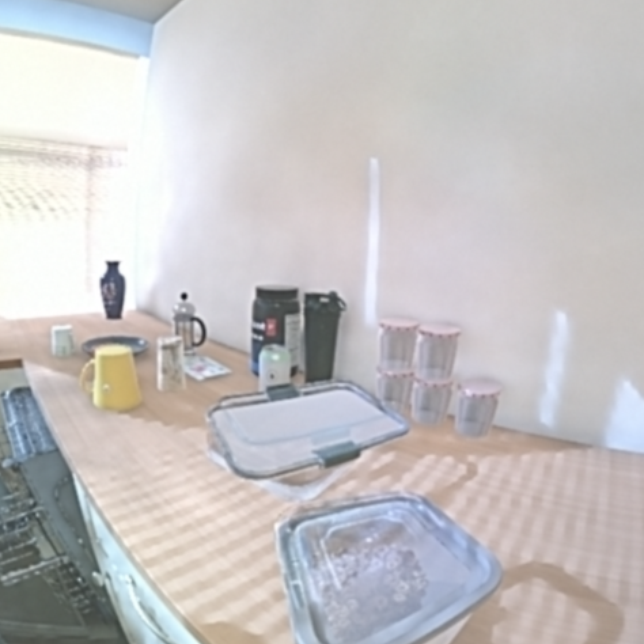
Q1. Estimate depth: the black shaker bottle at pixel 318,348. Give it in centimetres. Reply in plain English.
A1. 88.2 centimetres from the camera.

Q2. What's the range from the camera to the jars at pixel 391,353 in centimetres? Reply in plain English.
A2. About 75.9 centimetres from the camera.

Q3. camera to the clear lid at pixel 249,440 distance pls
Give it in centimetres. Reply in plain English.
A3. Around 51.6 centimetres.

Q4. What's the as-the-crow-flies distance from the dishwasher rack at pixel 12,523 to the black shaker bottle at pixel 318,348 in centimetres? Reply in plain English.
A4. Around 91.4 centimetres.

